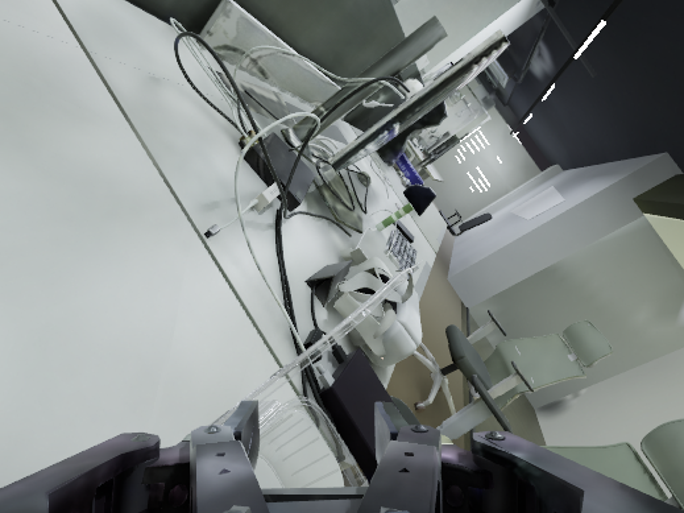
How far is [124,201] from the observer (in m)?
0.393

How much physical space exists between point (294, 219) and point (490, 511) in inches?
25.63

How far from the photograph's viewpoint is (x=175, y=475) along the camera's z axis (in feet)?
0.356

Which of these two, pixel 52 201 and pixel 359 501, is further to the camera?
pixel 52 201

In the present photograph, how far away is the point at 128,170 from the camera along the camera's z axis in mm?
422

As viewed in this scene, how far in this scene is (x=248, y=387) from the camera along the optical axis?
402 millimetres

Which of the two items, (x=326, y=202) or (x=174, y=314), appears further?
(x=326, y=202)

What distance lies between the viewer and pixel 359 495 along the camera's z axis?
95 millimetres

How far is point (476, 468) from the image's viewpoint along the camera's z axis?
0.112 meters

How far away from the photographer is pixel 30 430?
0.756 feet

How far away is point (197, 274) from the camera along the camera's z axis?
426 mm

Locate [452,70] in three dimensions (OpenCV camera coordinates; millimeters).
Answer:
(186, -315, 695)

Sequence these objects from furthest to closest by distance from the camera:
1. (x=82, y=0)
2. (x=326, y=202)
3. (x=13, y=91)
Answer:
1. (x=326, y=202)
2. (x=82, y=0)
3. (x=13, y=91)

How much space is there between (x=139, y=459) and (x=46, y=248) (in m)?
0.262

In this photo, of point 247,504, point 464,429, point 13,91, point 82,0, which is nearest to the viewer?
point 247,504

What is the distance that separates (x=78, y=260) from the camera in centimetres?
31.4

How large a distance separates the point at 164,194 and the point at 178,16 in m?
0.546

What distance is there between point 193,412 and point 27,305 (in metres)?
0.145

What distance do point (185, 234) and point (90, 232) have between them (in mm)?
116

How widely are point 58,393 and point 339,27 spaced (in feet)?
4.019

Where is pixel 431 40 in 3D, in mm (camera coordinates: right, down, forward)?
(200, -487, 919)

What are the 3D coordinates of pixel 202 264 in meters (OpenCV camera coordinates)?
(-0.153, 0.008, 0.443)

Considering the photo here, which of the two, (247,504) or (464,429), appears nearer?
(247,504)
